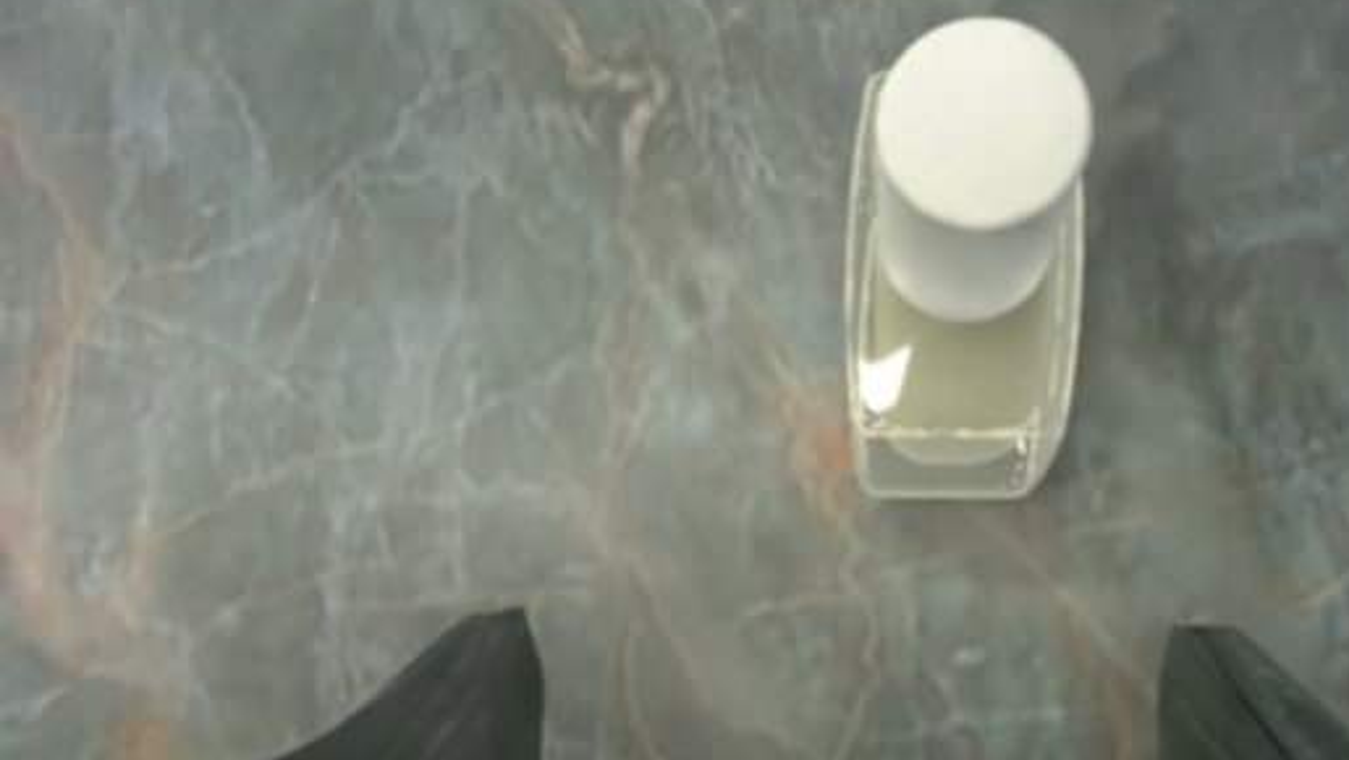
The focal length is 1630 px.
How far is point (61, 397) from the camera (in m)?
0.183
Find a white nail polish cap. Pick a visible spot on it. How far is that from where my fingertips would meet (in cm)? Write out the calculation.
Where the fingertips would meet: pixel (851, 580), depth ≈ 14.2 cm
White nail polish cap: pixel (973, 226), depth ≈ 11.5 cm
Forward = object depth - fingertip depth = 11.5 - 14.2 = -2.7 cm
Right of the fingertips ≈ 0.8 cm
Down from the fingertips ≈ -2.5 cm
Distance = sqrt(forward^2 + right^2 + down^2) = sqrt((-2.7)^2 + 0.8^2 + (-2.5)^2) = 3.8 cm
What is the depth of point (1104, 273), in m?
0.179
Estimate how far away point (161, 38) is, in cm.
18.9
